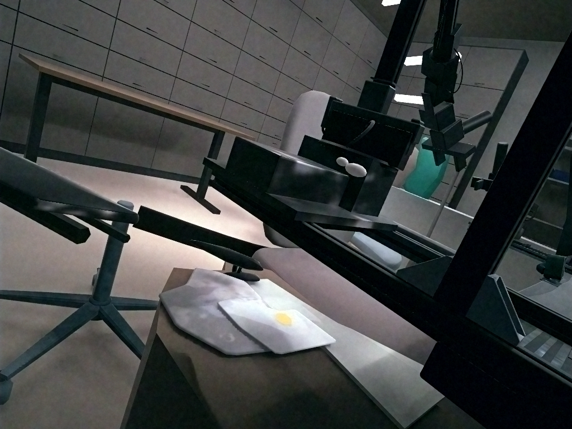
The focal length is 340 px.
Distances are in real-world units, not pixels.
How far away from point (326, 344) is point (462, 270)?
257mm

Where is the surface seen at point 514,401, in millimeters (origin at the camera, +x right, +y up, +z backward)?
(118, -96, -174)

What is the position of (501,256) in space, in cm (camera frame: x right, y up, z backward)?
(12.5, -2.4, -19.6)

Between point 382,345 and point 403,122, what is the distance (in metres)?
0.313

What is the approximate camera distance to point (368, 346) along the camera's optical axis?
0.464m

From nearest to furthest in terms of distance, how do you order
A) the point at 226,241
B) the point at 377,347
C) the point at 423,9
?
the point at 423,9, the point at 377,347, the point at 226,241

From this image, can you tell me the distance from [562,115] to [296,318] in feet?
1.157

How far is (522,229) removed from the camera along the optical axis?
3.766ft

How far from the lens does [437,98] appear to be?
56.4 cm

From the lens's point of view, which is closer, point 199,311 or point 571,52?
point 571,52

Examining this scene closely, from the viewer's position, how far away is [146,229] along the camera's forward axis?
3.335ft

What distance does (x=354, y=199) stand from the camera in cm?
36.9

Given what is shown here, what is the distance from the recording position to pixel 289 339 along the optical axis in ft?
1.299

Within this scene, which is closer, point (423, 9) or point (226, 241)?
point (423, 9)

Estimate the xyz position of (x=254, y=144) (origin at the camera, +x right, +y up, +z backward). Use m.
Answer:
(-0.030, 0.065, -0.317)

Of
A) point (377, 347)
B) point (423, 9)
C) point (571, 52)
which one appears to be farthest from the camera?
point (377, 347)

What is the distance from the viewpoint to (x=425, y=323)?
0.684 feet

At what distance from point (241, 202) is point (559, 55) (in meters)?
0.260

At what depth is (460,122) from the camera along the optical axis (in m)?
0.609

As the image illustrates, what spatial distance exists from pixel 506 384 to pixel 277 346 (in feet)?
0.796

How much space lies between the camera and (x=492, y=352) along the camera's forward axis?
7.22 inches

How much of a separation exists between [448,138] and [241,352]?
1.678ft

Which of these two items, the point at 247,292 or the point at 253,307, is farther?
the point at 247,292
